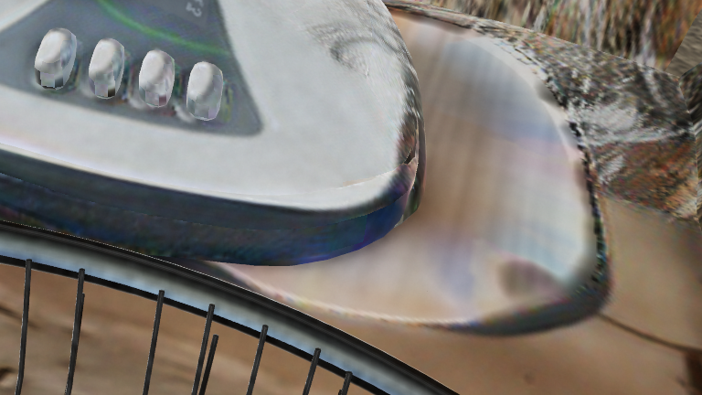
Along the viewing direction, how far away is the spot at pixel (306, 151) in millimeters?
349 mm
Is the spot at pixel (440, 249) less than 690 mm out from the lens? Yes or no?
yes
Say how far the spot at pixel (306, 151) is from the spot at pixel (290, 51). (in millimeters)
53 mm
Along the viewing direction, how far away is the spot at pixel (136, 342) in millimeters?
304 mm
